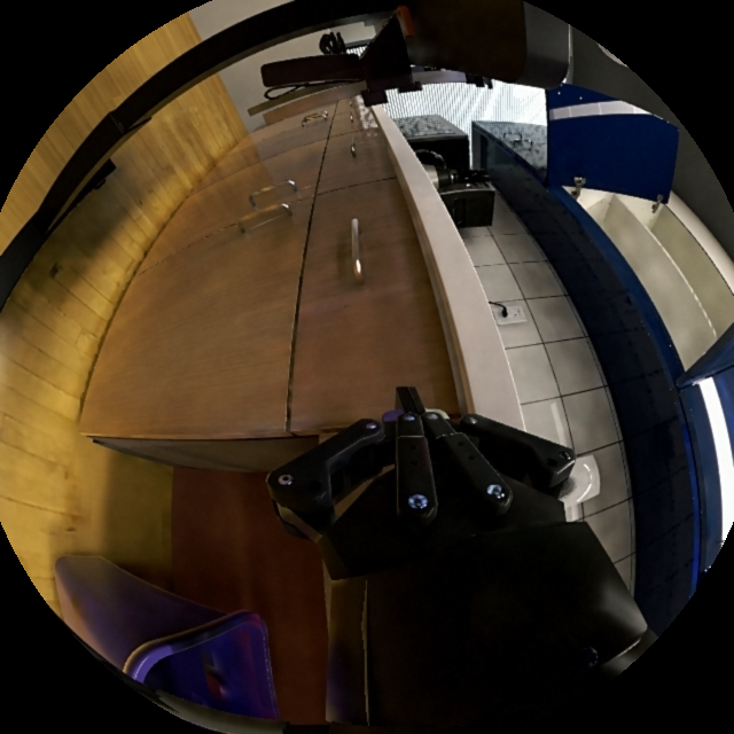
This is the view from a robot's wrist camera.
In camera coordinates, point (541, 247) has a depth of 100.6 cm.
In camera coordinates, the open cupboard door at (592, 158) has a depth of 57.3 cm.
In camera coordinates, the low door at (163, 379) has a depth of 32.3 cm.
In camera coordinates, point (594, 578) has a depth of 2.6 cm.
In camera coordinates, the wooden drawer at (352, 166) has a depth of 47.9 cm.
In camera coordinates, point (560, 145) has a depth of 57.5 cm.
